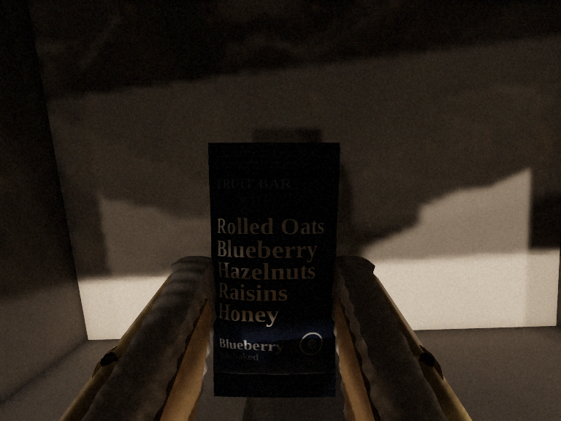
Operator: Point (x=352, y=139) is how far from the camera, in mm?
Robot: I'd say 196mm.
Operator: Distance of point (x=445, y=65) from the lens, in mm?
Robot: 184mm, roughly.
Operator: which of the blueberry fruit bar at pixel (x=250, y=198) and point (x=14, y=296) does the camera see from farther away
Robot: Point (x=14, y=296) lies farther out.
